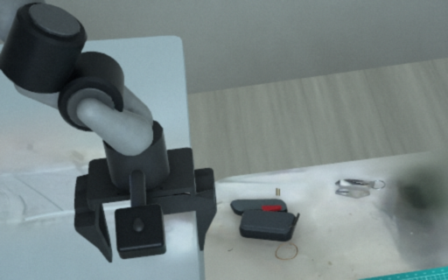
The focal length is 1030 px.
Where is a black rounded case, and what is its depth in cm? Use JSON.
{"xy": [276, 230], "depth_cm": 121.5}
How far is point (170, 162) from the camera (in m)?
0.991
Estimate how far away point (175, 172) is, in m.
0.976
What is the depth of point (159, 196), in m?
0.958
